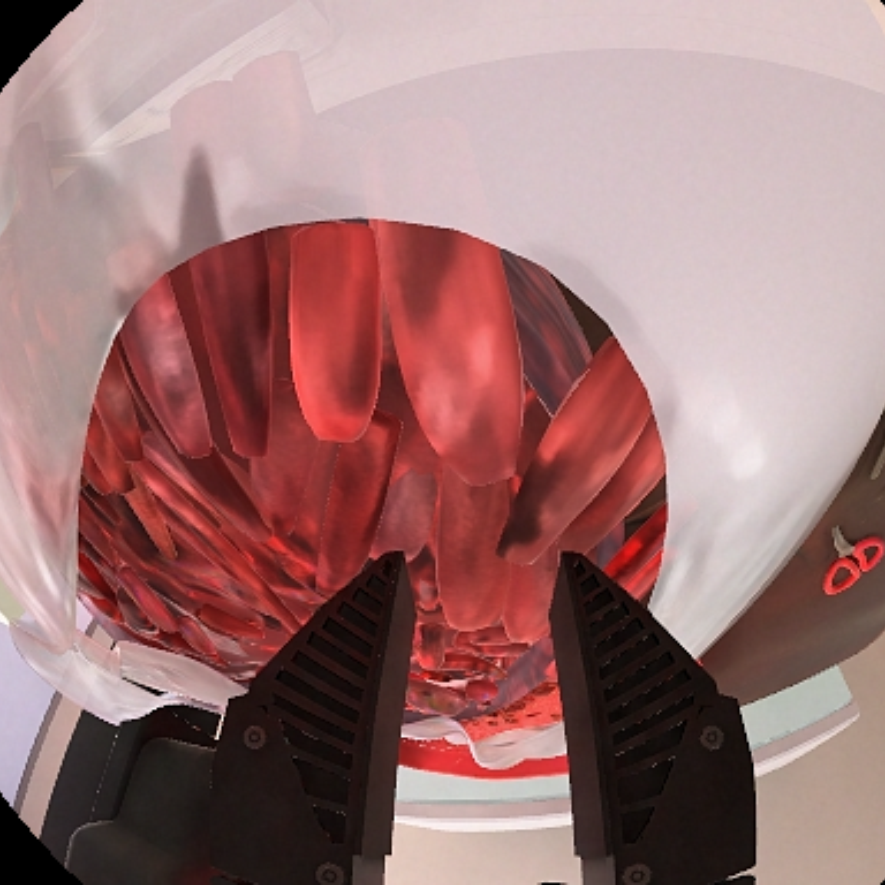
- the red handled scissors depth estimate: 30.8 cm
- distance from fingertips to the chili @ <441, 701>: 11.8 cm
- the surface at <542, 346> offset from the jaw tips along pointing direction: 1.3 cm
